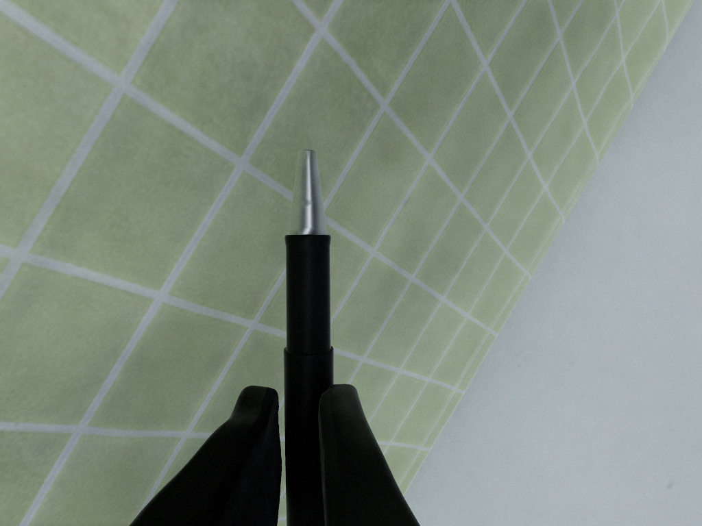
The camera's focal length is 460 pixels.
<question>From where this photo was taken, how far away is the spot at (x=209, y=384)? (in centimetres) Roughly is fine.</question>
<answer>17</answer>
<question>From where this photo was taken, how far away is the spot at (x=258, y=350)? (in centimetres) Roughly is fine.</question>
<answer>18</answer>
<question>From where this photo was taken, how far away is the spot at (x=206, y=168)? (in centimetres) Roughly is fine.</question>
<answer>13</answer>
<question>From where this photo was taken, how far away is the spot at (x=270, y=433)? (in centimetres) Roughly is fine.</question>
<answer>8</answer>
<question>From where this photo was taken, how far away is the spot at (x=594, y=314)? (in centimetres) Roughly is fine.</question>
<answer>31</answer>
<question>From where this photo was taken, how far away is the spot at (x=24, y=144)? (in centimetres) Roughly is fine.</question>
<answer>10</answer>
